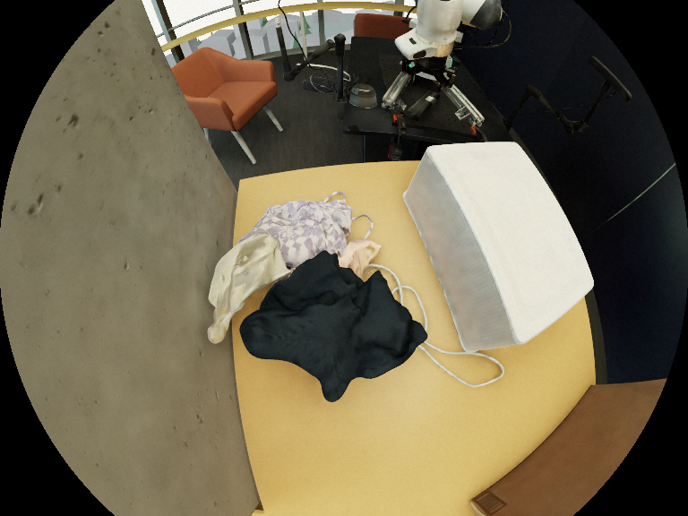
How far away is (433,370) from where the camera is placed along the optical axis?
0.39 m

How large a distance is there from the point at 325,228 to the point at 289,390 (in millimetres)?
299

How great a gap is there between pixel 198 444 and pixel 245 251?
304 mm

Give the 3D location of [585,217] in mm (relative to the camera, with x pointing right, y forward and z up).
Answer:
(1943, 1185, 328)

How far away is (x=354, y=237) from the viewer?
1.590ft

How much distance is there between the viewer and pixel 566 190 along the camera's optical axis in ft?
4.37

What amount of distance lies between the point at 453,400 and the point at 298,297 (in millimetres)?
352

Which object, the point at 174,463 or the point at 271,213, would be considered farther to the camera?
the point at 271,213

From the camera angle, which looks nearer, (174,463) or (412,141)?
(174,463)

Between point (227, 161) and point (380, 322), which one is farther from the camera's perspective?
point (227, 161)

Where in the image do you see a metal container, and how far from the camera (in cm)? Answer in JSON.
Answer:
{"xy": [365, 100], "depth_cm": 62.2}

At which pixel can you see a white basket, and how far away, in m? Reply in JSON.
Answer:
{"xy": [509, 258], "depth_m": 0.303}

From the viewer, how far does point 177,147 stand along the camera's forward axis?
0.28 m

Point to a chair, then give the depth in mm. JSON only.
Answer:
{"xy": [247, 85], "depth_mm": 1214}

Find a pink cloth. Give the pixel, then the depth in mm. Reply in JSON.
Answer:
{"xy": [356, 257], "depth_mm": 414}

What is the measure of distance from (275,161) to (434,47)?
1.37 metres

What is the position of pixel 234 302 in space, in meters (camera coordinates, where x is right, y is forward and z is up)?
(-0.163, 0.324, -0.066)

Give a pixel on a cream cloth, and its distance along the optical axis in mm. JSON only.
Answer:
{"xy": [239, 284], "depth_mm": 330}

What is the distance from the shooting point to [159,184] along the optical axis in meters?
0.24

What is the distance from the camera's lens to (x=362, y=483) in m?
0.31

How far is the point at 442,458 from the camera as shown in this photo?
321 millimetres

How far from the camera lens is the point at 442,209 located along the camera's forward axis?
1.241 ft

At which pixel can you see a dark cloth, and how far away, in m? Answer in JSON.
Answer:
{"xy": [313, 334], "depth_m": 0.278}
